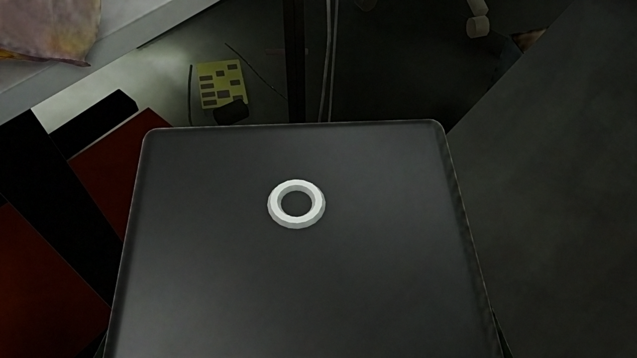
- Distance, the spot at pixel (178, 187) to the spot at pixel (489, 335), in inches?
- About 2.9 in
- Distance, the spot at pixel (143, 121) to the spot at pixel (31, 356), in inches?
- About 23.0 in
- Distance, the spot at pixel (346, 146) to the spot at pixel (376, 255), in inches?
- About 1.2 in
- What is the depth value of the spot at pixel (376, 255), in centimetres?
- About 10.3 cm
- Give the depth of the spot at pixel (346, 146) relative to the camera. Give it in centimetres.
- About 11.9 cm
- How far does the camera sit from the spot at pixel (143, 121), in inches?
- About 48.6 in
